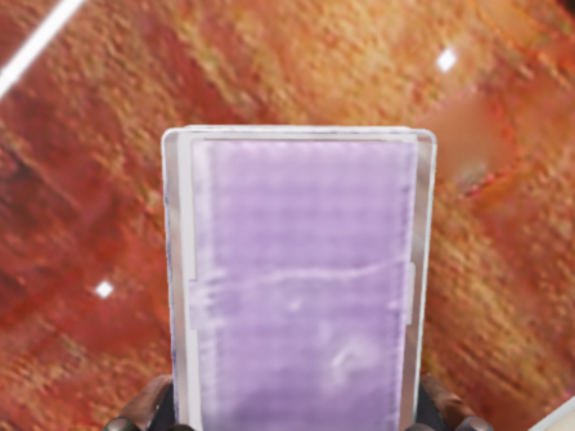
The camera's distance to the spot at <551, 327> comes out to 21 cm.
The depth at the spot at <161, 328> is 21 cm.
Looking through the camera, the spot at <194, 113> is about 18 cm away.
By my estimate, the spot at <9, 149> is 19 cm from the camera.
